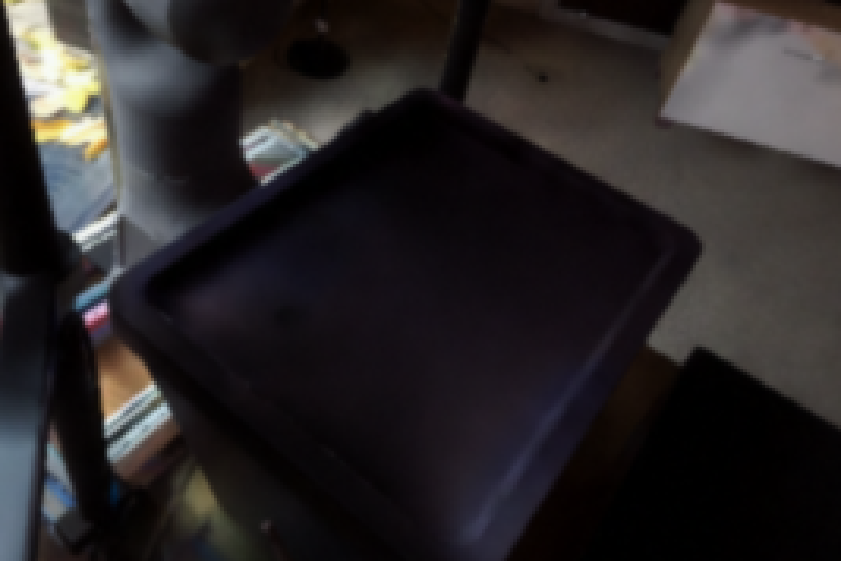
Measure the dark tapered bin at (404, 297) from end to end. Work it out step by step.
Real size ~ 27.9 cm
Opposite edges: (227, 207), (585, 435)
Size in pixels = sqrt((585 - 227)**2 + (435 - 207)**2) = 424 px
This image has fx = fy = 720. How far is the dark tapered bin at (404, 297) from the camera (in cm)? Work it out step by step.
Distance = focal length * real size / size in pixels = 720 * 27.9 / 424 = 47.4 cm
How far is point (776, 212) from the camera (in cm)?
218.0
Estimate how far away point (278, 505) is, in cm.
47.5
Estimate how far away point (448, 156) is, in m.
0.61
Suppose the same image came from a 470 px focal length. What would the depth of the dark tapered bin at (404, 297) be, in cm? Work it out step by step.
Distance = focal length * real size / size in pixels = 470 * 27.9 / 424 = 30.9 cm
